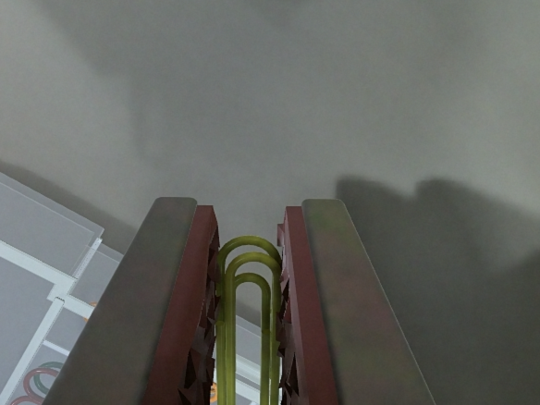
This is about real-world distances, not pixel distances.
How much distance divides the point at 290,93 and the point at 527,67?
0.153 feet

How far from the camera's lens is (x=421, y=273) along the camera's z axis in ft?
0.41

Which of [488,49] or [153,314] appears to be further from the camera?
[488,49]

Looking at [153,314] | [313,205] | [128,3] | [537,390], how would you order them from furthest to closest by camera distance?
[537,390] → [128,3] → [313,205] → [153,314]

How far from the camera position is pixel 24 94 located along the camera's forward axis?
0.355 feet

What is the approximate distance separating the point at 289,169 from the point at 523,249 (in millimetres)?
56

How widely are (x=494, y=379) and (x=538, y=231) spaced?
41 mm

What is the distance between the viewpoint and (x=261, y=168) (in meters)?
0.11

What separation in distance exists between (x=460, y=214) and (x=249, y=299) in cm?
5.1

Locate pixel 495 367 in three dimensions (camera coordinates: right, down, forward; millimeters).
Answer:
(56, 41, 134)

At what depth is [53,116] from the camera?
0.361ft

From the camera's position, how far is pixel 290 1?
0.10 metres

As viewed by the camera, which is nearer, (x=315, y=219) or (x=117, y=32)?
(x=315, y=219)

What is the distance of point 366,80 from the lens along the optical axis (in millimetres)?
108

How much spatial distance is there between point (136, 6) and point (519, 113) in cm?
7.8

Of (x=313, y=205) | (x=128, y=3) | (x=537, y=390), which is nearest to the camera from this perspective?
(x=313, y=205)

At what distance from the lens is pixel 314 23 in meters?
0.10

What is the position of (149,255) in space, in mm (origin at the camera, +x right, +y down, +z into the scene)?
(-12, 5, 54)

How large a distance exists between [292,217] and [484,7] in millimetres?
66

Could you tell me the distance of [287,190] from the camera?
11.6 centimetres

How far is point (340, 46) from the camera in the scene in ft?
0.34

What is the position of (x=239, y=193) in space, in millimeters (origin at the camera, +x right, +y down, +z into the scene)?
(-7, -2, 116)
